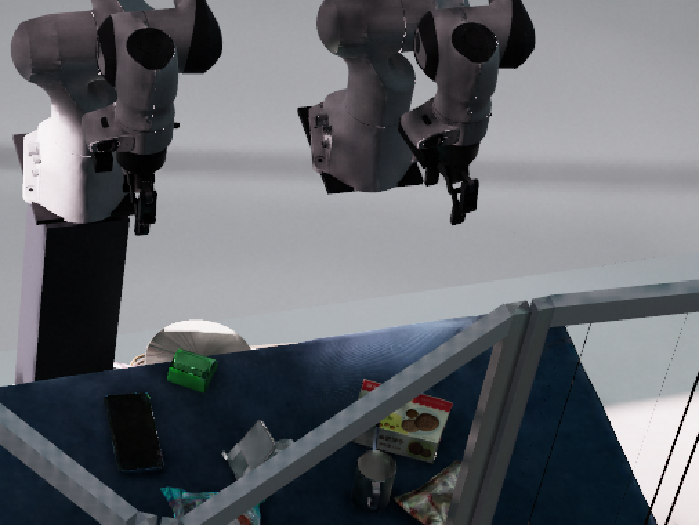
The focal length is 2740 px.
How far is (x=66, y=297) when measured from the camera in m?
4.63

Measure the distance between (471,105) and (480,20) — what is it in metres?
0.14

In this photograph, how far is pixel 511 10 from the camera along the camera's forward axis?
13.563 feet

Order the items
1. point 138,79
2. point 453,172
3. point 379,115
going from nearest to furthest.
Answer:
point 138,79 < point 453,172 < point 379,115

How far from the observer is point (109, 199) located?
4.51m

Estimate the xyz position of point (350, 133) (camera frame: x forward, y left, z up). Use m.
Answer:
(4.589, -0.001, 0.216)

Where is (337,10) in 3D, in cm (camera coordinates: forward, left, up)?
(438.2, 1.9, 40.3)

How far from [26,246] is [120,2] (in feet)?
1.99

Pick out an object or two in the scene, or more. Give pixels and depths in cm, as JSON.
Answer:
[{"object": "green toy block", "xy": [183, 364], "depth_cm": 452.9}, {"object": "black smartphone", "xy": [123, 409], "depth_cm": 449.8}, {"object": "silver metal cup", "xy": [365, 493], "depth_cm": 439.7}]

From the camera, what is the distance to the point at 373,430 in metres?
4.49

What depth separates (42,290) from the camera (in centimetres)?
460.4

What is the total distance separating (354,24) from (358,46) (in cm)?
4.0

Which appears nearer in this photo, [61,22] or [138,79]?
[138,79]

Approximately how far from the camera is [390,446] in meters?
4.51

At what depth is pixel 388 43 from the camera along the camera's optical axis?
4411 millimetres

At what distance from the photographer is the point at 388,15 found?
439.3 centimetres

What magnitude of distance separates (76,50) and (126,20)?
0.31 meters

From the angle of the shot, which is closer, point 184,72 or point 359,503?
point 184,72
